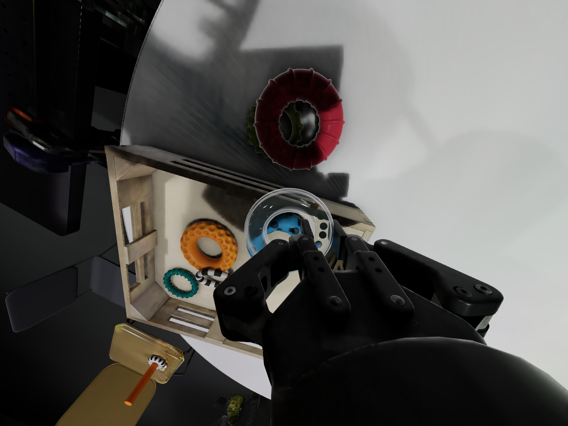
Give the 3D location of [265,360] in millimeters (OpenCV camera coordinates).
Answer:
(-8, 60, 70)

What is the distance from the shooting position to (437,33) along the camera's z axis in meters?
0.16

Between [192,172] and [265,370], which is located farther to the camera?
[265,370]

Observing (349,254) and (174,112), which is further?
(174,112)

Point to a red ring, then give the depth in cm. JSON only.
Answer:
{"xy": [312, 91], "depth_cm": 16.3}

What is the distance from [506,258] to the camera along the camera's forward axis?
0.760 feet

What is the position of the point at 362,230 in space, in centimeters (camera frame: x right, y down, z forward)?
(8.4, 1.9, 18.4)

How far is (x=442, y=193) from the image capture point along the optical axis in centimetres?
21.1

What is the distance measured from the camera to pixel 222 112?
206 mm

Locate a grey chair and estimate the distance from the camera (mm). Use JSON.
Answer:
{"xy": [46, 297], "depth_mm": 1084}

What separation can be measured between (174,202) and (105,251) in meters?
1.61

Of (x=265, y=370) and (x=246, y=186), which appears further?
(x=265, y=370)

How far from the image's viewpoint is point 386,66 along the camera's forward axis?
17.4 cm

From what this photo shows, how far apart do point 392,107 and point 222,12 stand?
0.20 m

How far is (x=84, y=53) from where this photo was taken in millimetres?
225

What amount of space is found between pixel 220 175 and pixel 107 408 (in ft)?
5.64

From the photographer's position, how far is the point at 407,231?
0.768ft

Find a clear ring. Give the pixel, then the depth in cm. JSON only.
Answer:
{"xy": [310, 204], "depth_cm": 14.2}

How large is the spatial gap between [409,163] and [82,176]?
51.7 cm

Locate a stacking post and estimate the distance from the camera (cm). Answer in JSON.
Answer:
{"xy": [153, 362], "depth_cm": 101.8}

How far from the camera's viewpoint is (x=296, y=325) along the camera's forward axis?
0.222 feet

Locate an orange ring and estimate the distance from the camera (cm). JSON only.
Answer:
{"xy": [230, 250], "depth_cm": 25.0}
